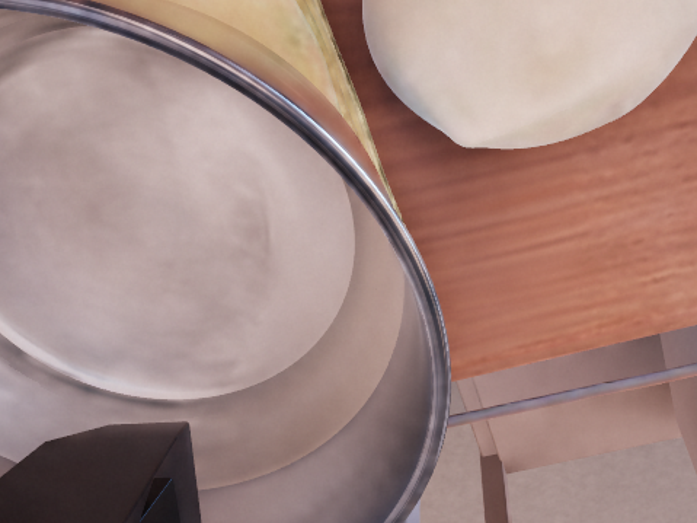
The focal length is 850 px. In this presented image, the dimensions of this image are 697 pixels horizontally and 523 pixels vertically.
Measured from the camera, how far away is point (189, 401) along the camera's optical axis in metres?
0.192

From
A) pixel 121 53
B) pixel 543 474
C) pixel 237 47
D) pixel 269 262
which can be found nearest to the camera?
pixel 237 47

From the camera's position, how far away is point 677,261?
0.575 ft

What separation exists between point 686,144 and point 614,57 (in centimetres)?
5.5

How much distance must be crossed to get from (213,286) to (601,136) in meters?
0.084

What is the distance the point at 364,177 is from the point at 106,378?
10.5 cm

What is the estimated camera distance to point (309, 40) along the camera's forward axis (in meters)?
0.150

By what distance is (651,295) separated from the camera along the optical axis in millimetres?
180

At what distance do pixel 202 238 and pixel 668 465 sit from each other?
112.7 centimetres

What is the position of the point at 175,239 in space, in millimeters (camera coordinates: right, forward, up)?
(-34, 172, 4)

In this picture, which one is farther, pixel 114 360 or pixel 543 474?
pixel 543 474

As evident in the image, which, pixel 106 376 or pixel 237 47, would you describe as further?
pixel 106 376

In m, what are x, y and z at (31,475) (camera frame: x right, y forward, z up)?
(-0.025, 0.069, -0.017)

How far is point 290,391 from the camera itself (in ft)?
0.607

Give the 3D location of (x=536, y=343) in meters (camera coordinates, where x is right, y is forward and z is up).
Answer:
(0.042, 0.189, -0.018)

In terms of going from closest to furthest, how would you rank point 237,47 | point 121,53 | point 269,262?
point 237,47 → point 121,53 → point 269,262

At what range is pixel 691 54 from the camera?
15.3 centimetres

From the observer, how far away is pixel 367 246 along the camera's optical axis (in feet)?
0.546

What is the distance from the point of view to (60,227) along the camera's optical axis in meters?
0.172

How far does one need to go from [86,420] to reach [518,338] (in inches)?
3.81

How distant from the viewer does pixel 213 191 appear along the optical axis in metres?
0.165

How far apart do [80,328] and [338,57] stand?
0.080m

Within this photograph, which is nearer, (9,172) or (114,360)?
(9,172)
